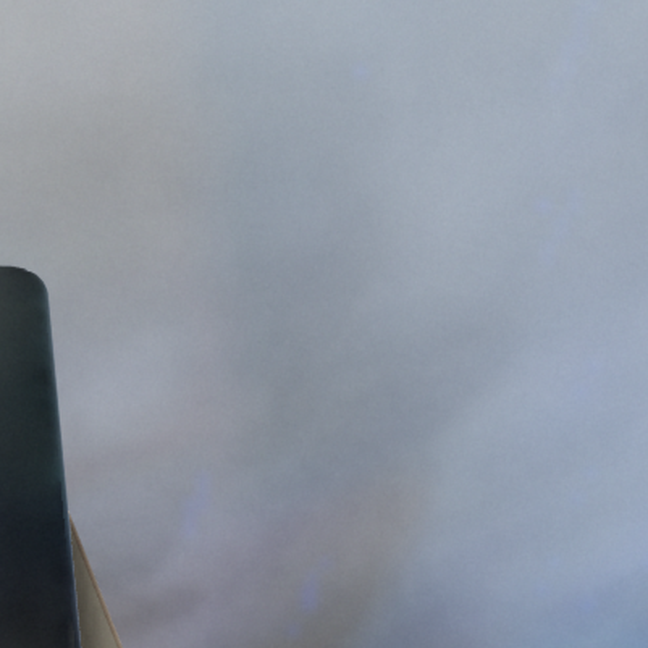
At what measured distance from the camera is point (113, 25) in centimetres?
57.2

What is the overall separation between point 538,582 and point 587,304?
435mm

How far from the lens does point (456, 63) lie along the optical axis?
715 mm

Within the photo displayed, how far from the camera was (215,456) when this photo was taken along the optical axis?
0.837m

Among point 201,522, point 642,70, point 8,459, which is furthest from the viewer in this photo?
point 201,522

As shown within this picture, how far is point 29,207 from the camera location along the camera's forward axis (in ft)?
2.020

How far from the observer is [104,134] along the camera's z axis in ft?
2.005

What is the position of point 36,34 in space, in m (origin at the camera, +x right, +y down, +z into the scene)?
(-0.164, -0.165, 0.553)

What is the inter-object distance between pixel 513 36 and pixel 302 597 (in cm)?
58.8

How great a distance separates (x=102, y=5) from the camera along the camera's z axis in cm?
56.2

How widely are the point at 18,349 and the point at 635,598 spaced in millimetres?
1374

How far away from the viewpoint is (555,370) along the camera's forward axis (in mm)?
1002

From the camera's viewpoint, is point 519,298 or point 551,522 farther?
point 551,522

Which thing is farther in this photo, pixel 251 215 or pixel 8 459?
pixel 251 215

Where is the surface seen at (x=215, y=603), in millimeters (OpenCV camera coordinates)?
(-103, 263, 958)

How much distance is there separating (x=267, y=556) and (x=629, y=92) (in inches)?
20.58

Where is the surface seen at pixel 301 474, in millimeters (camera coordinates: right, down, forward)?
(-21, 134, 906)

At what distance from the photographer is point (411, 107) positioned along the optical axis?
718 mm

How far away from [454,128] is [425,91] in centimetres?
4.7

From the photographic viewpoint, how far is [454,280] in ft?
2.795

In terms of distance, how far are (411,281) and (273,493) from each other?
23.2cm

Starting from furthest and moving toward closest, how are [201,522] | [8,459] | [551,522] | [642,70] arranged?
[551,522] > [201,522] > [642,70] > [8,459]
